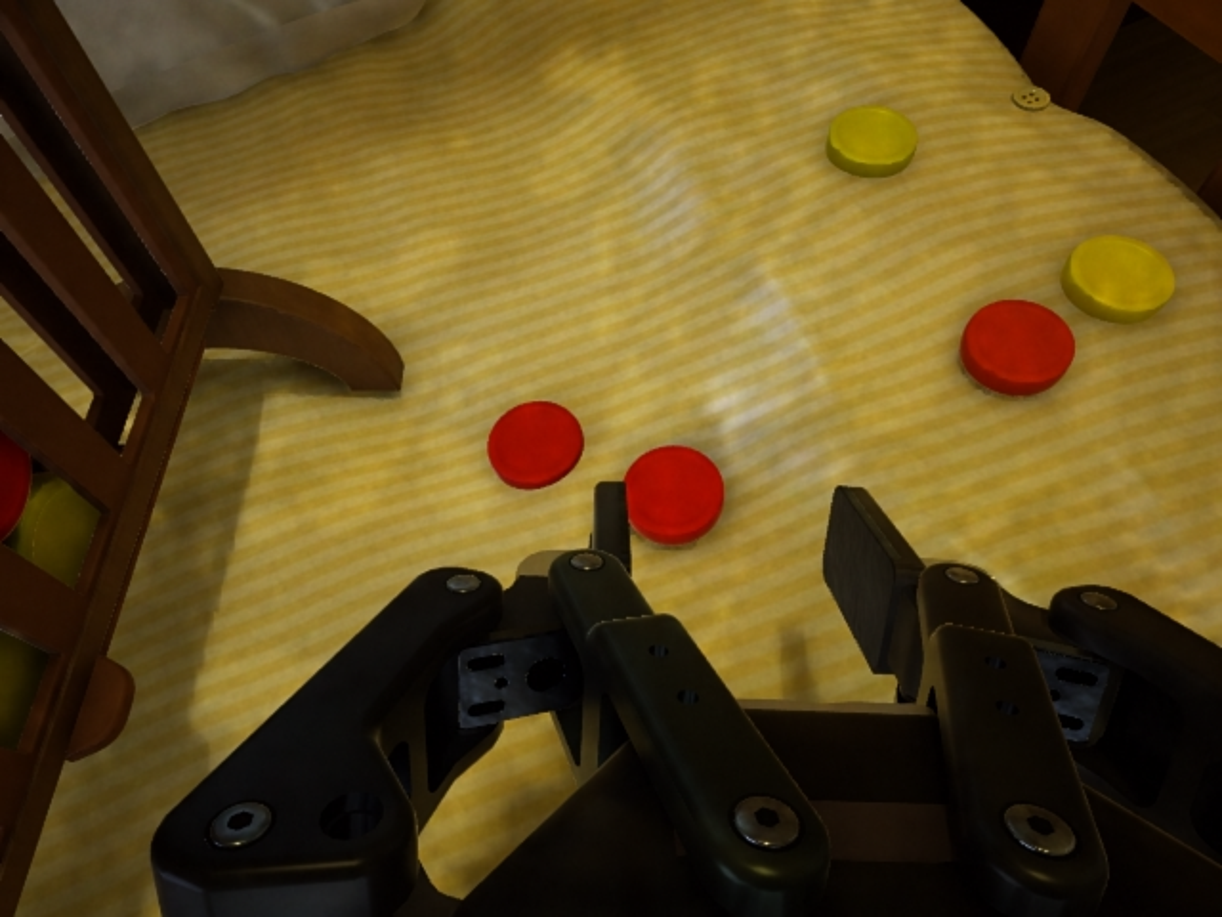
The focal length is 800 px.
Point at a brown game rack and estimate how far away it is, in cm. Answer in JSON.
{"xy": [209, 308], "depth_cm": 23.9}
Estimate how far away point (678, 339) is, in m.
0.277
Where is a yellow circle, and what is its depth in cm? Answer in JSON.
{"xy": [1102, 264], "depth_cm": 25.9}
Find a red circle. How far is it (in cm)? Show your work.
Position in the image: (686, 480)
Opposite edges: (668, 445), (682, 544)
Span in pixels = √((682 - 668)² + (544 - 445)²) = 100 px
Actual span ≈ 3.3 cm
Distance = focal length × actual span / span in pixels = 800 × 3.3 / 100 = 26.4 cm
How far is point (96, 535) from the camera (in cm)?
19.2
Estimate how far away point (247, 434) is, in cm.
28.1
